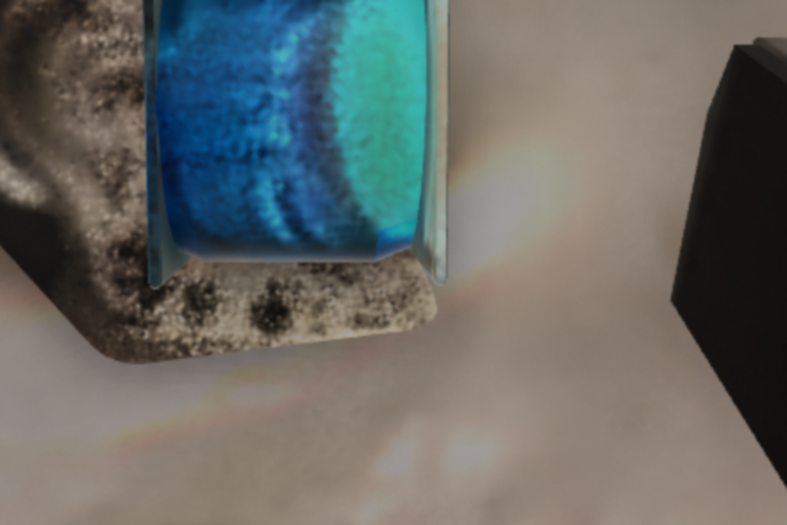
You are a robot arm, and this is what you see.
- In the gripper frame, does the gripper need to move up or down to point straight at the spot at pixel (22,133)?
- Down.
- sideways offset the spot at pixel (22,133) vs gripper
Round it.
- 4cm left.
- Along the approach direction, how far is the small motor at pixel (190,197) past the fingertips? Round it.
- About 1cm.
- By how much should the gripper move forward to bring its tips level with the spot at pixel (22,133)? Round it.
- About 3cm.
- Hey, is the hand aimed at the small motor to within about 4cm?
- Yep.
